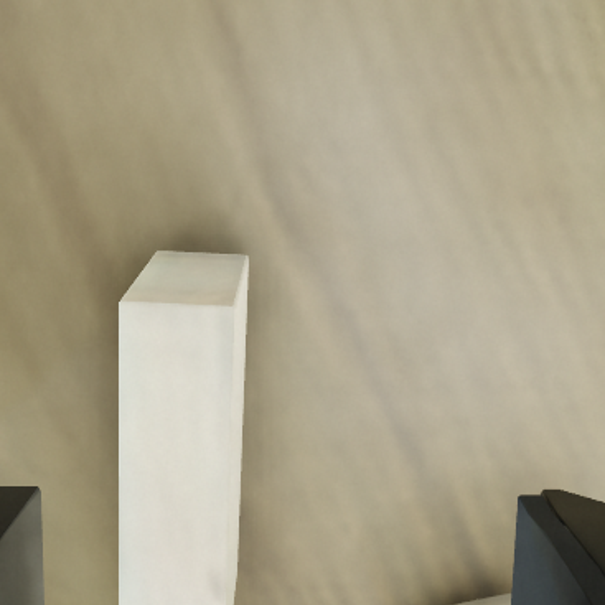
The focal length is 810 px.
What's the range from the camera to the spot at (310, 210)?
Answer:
Approx. 13.0 cm
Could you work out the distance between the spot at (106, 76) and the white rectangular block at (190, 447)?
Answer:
Approx. 5.8 cm
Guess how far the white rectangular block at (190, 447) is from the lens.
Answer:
Approx. 10.8 cm
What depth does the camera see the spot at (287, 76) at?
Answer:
Approx. 12.4 cm
